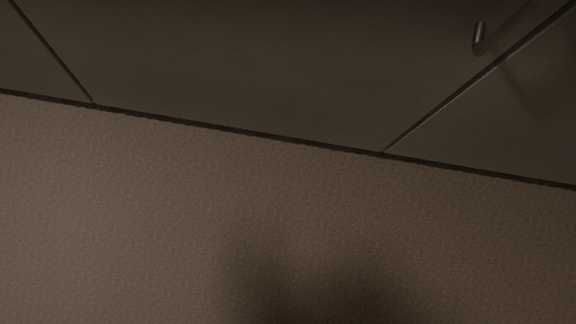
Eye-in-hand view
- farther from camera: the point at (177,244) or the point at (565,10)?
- The point at (177,244)
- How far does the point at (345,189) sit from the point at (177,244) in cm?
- ~27.9 cm
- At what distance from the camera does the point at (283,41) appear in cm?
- ~66.7 cm
